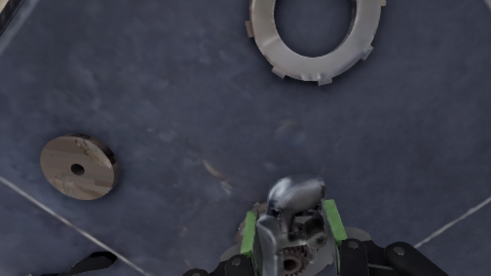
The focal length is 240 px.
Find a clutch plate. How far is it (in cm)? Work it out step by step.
Position in the image: (323, 71)
Opposite edges: (249, 17), (379, 17)
Size in pixels = 379 - 249 = 130 px
Real size ≈ 9.8 cm
Distance from the camera = focal length × real size / size in pixels = 240 × 9.8 / 130 = 18.1 cm
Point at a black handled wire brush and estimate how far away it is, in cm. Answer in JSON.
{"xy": [90, 264], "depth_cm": 25.4}
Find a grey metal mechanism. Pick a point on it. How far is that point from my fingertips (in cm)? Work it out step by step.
Where the fingertips would meet: pixel (291, 217), depth ≈ 16.0 cm
Grey metal mechanism: pixel (281, 237), depth ≈ 14.3 cm
Ahead = object depth - fingertip depth = 14.3 - 16.0 = -1.7 cm
Right of the fingertips ≈ -0.7 cm
Down from the fingertips ≈ 0.7 cm
Distance = √(ahead² + right² + down²) = √((-1.7)² + (-0.7)² + 0.7²) = 2.0 cm
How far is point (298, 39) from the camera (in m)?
0.194
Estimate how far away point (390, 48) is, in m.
0.197
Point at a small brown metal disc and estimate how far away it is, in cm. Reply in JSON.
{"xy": [95, 166], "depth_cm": 21.7}
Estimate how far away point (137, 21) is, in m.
0.187
